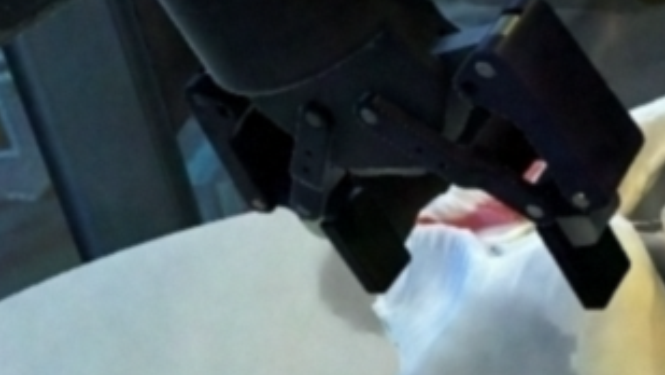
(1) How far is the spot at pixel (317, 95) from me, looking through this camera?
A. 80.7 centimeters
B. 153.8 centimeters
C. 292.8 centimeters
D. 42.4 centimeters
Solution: D
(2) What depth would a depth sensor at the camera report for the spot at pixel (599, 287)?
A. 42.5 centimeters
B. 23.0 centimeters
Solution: A
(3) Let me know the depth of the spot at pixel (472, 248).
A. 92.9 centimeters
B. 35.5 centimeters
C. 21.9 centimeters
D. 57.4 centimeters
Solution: D
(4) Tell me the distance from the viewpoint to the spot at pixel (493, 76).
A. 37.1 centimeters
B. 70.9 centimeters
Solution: A
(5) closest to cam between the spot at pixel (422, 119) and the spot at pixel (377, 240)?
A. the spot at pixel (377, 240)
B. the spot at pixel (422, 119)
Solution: B
